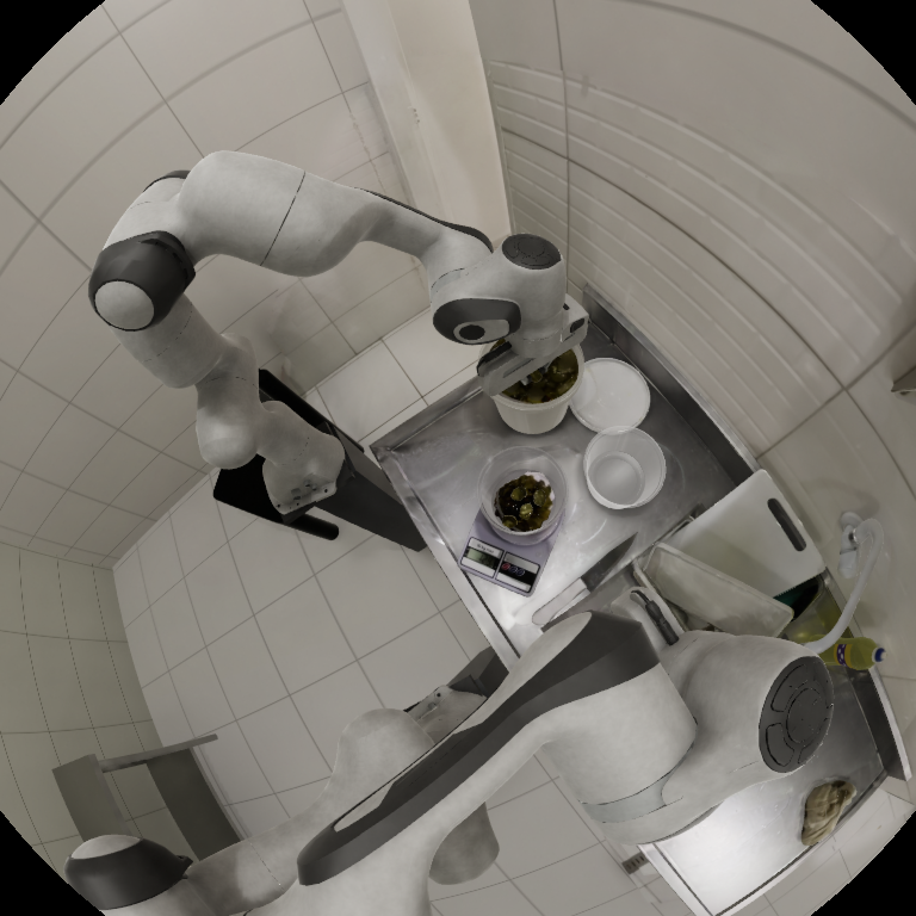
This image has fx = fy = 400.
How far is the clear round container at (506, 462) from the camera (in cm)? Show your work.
True size ≈ 15.5 cm
Edges: (490, 522), (554, 458)
Size in the image = √((554 − 490)² + (522 − 458)²) = 91 px
Distance from the camera = focal length × true size ÷ size in the image = 400 × 15.5 ÷ 91 = 68.1 cm
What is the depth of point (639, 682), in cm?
18.3
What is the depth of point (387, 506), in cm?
114.5
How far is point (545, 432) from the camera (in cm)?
83.3
